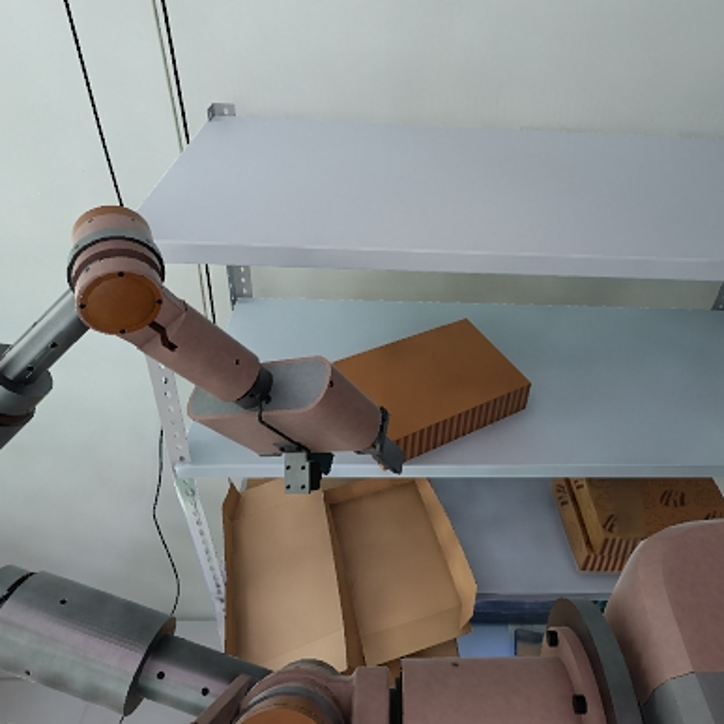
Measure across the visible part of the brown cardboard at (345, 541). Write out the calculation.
Actual size ≈ 14.9 cm
Edge pixels: (337, 505), (355, 579)
Size in the image = √((355 - 337)² + (579 - 505)²) = 76 px
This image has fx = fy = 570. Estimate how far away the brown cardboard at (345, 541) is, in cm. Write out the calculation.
Depth = focal length × actual size / size in the image = 570 × 14.9 / 76 = 111.8 cm
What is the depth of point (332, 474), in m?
0.83
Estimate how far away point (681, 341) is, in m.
1.10
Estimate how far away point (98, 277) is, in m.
0.35
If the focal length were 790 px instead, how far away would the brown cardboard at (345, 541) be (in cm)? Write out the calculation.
Depth = focal length × actual size / size in the image = 790 × 14.9 / 76 = 154.9 cm
